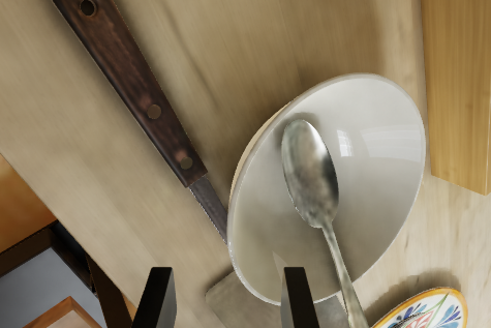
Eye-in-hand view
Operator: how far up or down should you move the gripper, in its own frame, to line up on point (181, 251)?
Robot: down: 5.0 centimeters
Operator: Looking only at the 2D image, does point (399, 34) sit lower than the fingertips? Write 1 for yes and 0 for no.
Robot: 0
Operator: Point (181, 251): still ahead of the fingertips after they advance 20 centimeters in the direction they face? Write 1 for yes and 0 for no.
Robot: 0
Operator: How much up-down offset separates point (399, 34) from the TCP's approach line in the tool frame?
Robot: up: 7.3 centimeters
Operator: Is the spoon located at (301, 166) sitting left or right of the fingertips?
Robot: right
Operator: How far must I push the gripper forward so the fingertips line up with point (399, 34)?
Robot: 17.4 centimeters
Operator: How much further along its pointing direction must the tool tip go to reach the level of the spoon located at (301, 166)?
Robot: 10.9 centimeters
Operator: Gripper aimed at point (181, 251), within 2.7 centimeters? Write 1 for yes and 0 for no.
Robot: 0
